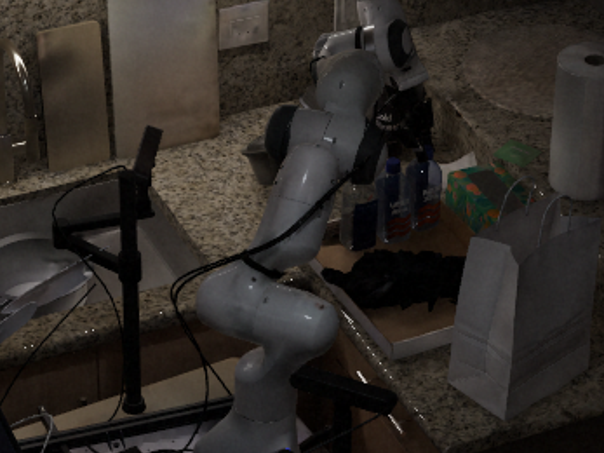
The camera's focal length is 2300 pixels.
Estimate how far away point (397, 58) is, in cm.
431.2
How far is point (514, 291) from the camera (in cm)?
401.6
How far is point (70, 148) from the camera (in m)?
4.76
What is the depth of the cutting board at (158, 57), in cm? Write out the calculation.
Physical size ≈ 23.7 cm
Edges: (109, 60), (217, 54)
Size in pixels = √((217 − 109)² + (60 − 54)²) = 108 px
Distance from the camera = focal length × physical size ÷ size in pixels = 2300 × 23.7 ÷ 108 = 504.7 cm
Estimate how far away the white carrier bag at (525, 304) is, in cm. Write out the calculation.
Physical size ≈ 39.2 cm
Edges: (513, 418), (536, 202)
Size in pixels = √((536 − 513)² + (418 − 202)²) = 217 px
Distance from the camera = focal length × physical size ÷ size in pixels = 2300 × 39.2 ÷ 217 = 415.5 cm
